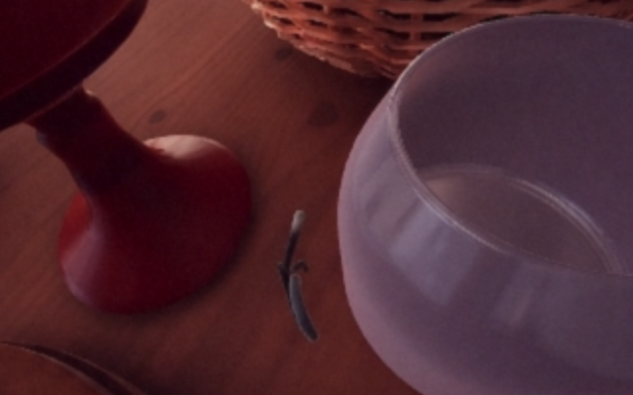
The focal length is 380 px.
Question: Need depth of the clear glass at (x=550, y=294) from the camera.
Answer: 53 millimeters

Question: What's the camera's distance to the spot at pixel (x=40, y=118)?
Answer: 84 millimeters

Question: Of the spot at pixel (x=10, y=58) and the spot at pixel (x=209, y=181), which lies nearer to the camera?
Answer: the spot at pixel (x=10, y=58)

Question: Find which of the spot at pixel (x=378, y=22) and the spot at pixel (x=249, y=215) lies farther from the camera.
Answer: the spot at pixel (x=249, y=215)

